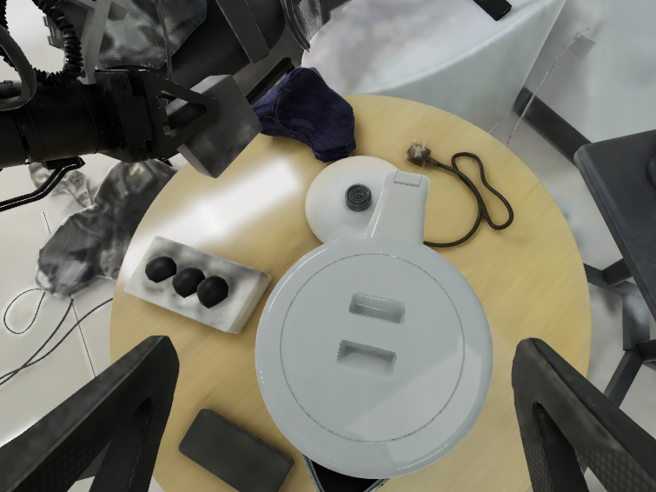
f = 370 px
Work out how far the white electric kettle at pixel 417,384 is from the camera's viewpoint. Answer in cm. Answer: Estimated at 18.7 cm.
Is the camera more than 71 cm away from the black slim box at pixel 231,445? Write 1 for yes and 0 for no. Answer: 0
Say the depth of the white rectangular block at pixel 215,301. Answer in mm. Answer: Its depth is about 442 mm.
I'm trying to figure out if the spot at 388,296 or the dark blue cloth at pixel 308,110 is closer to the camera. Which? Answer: The spot at 388,296 is closest.
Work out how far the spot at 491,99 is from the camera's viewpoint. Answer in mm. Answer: Roughly 1062 mm.
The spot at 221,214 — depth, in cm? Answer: Close to 53.1 cm.
